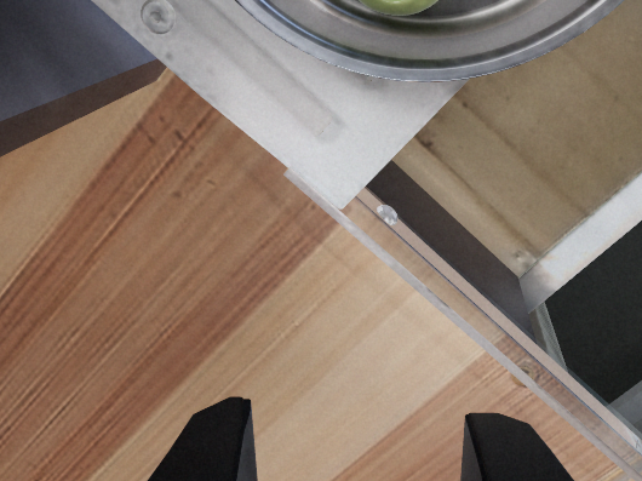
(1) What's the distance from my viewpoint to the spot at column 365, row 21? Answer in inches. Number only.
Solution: 6
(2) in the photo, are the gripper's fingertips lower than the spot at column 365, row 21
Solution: yes
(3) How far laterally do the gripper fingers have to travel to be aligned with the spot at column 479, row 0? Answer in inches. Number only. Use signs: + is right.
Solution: 1
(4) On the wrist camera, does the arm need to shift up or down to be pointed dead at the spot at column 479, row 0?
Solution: up
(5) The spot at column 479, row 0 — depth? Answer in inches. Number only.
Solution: 6
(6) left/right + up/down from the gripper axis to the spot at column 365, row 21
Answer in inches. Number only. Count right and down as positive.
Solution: (0, -3)
